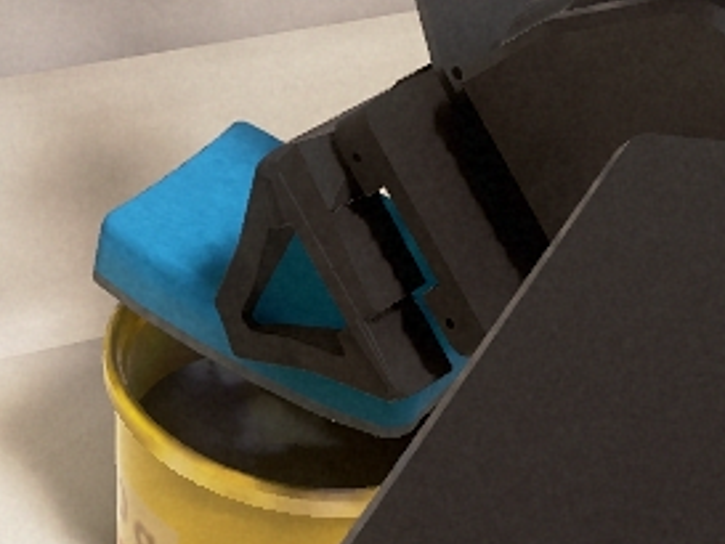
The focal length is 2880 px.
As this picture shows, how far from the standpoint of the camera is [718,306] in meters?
0.442

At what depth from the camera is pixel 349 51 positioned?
0.967 meters

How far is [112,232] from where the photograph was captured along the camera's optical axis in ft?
2.510

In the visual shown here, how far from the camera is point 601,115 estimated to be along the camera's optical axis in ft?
2.106

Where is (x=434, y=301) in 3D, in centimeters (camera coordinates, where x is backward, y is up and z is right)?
(-68.0, -0.7, 1.7)

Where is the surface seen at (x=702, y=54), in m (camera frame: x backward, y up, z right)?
(-0.617, 0.047, 0.073)

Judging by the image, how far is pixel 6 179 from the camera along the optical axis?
91.5 centimetres

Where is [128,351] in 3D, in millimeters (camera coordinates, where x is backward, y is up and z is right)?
(-829, -23, -67)

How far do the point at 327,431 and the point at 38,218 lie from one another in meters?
0.131

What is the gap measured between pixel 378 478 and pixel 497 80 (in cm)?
21.8

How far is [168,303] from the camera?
760 mm

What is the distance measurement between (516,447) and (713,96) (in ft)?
0.730

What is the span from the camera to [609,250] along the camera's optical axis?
1.510ft

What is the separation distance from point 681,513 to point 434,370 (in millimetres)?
306

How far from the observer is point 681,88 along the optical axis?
0.624m

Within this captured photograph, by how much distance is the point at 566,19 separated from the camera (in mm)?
641
